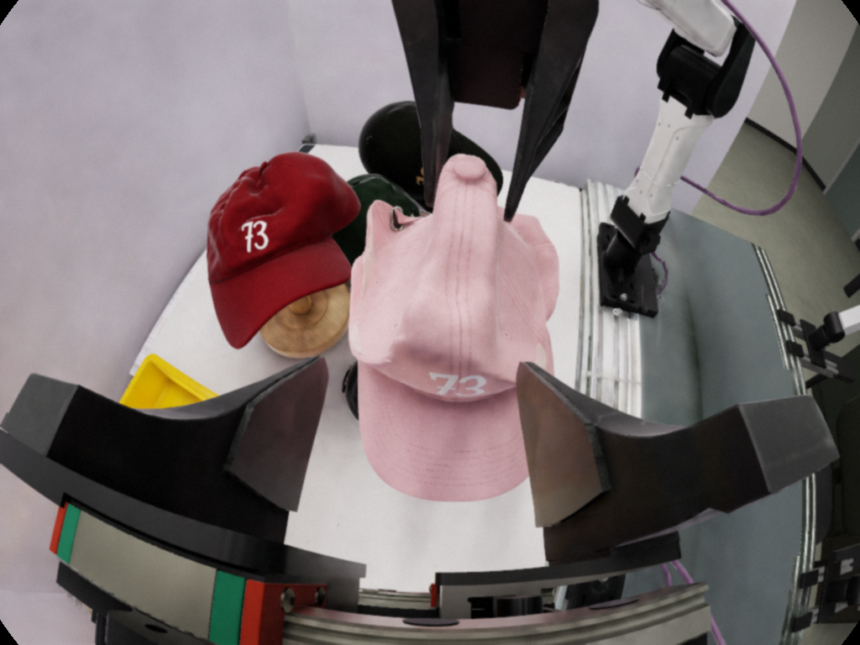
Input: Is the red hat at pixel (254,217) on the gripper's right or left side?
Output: left
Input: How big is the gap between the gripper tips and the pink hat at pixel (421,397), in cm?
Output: about 5.8 centimetres
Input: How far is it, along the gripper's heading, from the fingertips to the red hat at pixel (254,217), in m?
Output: about 0.220 metres
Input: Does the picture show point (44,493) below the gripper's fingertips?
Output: yes
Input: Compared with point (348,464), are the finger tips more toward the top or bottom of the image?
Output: top
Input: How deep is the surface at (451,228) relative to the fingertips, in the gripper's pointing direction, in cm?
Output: about 3.8 centimetres
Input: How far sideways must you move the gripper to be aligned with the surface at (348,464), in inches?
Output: left 4.1 inches
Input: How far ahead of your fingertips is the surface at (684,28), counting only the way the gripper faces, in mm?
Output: about 267 millimetres
